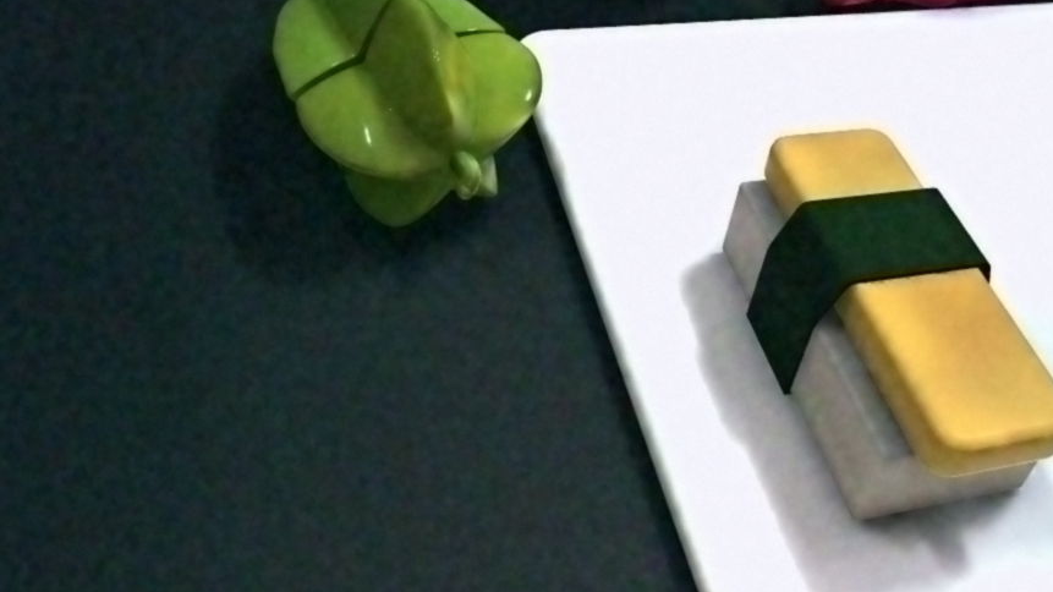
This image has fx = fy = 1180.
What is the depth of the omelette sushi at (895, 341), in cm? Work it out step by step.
Real size ≈ 7.8 cm
Opposite edges: (783, 137), (980, 495)
Apparent size = √((980 - 783)² + (495 - 137)²) = 409 px
Distance from the camera = focal length × real size / apparent size = 1180 × 7.8 / 409 = 22.5 cm
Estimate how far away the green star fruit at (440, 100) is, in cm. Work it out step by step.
Real size ≈ 4.9 cm
Opposite edges: (352, 194), (504, 33)
Apparent size = √((504 - 352)² + (194 - 33)²) = 221 px
Distance from the camera = focal length × real size / apparent size = 1180 × 4.9 / 221 = 26.2 cm
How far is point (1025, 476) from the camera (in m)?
0.219
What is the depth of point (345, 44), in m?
0.254
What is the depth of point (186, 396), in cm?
21.9
